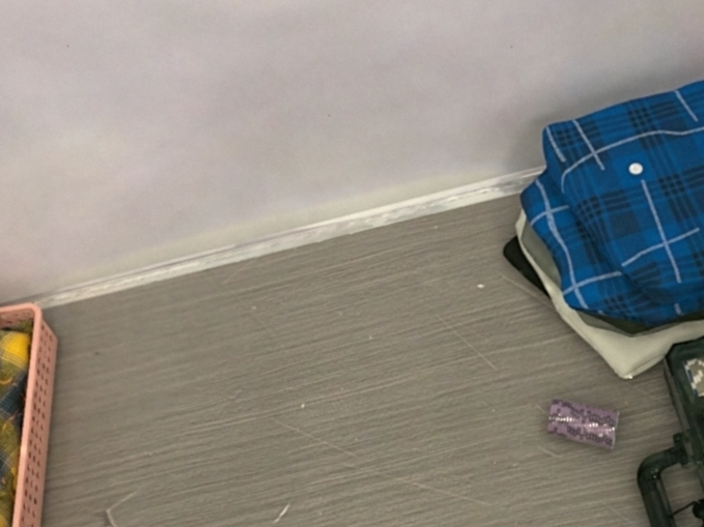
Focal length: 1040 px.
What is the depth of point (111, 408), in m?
1.255
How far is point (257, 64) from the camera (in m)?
1.091
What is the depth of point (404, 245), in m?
1.290
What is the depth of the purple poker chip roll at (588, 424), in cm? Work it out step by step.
Physical size: about 6.7 cm
Opposite edges: (549, 415), (615, 430)
Apparent size = sqrt((615 - 549)^2 + (430 - 415)^2) = 68 px
Distance = focal length * physical size / apparent size = 1040 * 6.7 / 68 = 102.5 cm
